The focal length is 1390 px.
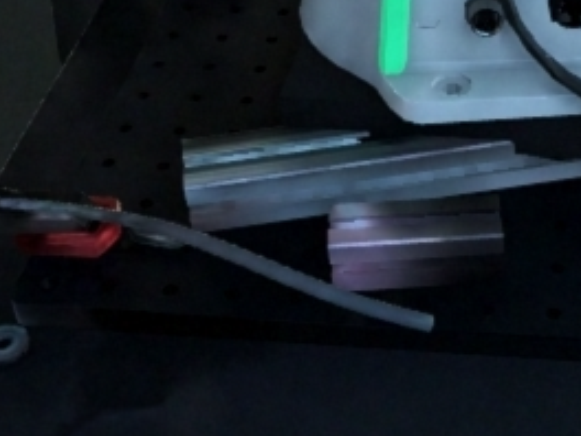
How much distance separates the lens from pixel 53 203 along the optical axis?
0.57 meters

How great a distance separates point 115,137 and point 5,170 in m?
0.05

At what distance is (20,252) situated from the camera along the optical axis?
2.011 feet

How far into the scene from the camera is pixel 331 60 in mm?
602

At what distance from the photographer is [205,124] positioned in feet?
2.12

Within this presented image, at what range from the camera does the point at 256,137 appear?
59.3 centimetres

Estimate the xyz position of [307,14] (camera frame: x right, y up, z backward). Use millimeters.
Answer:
(7, 91, -618)

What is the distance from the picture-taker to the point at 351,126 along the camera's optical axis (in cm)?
58.7

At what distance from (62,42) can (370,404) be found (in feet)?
1.19

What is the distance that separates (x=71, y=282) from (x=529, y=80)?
0.663ft

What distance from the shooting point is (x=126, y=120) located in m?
0.66

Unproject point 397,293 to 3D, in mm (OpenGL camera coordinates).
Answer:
(42, -30, -548)

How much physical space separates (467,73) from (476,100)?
0.02 metres

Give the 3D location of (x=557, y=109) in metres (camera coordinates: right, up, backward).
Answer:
(0.108, 0.044, -0.553)

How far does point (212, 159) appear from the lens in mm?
592

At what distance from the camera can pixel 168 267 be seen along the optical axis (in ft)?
1.89
